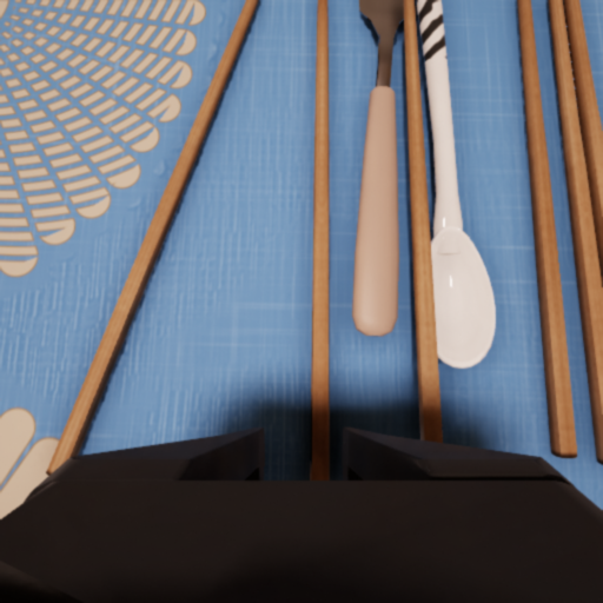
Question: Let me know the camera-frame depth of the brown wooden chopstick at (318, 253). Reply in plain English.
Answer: From the viewpoint of this photo, the brown wooden chopstick at (318, 253) is 148 millimeters away.

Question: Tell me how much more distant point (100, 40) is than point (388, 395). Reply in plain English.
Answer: The depth of point (100, 40) minus the depth of point (388, 395) comes out to 24 millimeters.

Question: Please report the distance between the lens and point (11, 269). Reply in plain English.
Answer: The z-distance from the camera to point (11, 269) is 154 millimeters.

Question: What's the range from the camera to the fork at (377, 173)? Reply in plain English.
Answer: Along the camera's viewing axis, the fork at (377, 173) is 151 millimeters out.

